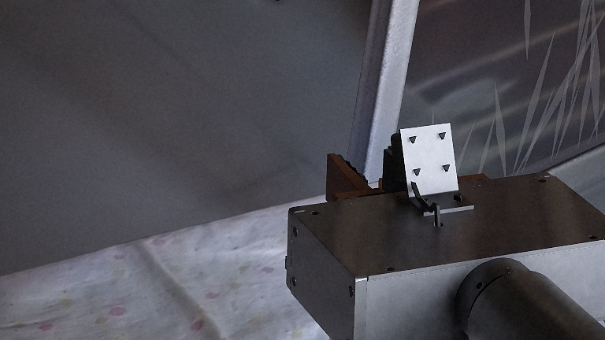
Query: From where this photo was taken, how far away is the spot at (x=441, y=148)?
Result: 101.7 cm
Query: I want to know how far the spot at (x=406, y=131) is from the camera.
Result: 101.1 cm
Query: How far away from the viewer does the spot at (x=448, y=168) sit?
Result: 101.6 cm
Query: Would you say the spot at (x=350, y=234) sits under 230 cm away from the camera? Reply YES or NO.
Result: YES
Query: Depth estimate for the spot at (x=418, y=250), please.
Result: 96.1 cm
Query: the spot at (x=476, y=256) further than 70 cm from cam
Reply YES or NO.
Result: YES
Query: Please report the distance between the lens and the spot at (x=384, y=182).
Result: 110.2 cm
